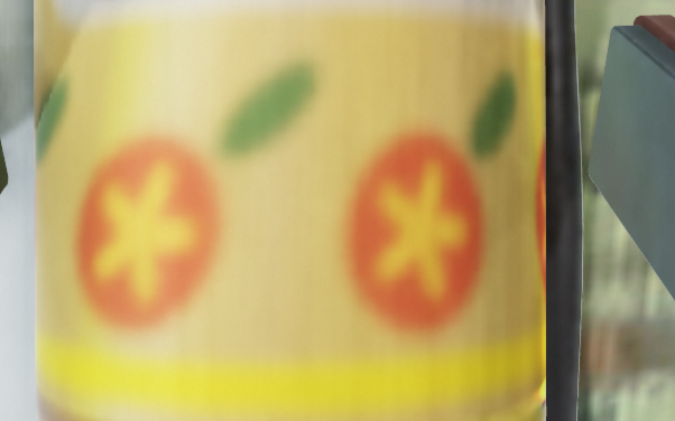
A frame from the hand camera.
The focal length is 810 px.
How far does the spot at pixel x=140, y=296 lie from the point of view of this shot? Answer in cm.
8.1 cm
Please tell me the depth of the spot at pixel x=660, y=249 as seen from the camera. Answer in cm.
8.3 cm
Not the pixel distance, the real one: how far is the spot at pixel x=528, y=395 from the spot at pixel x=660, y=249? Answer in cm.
2.2 cm
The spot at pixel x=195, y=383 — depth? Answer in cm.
7.9 cm
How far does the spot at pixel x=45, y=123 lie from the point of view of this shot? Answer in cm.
9.1 cm
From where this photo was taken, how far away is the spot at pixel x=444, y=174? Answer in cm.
8.2 cm
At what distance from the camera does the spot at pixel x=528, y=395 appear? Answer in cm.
9.3 cm
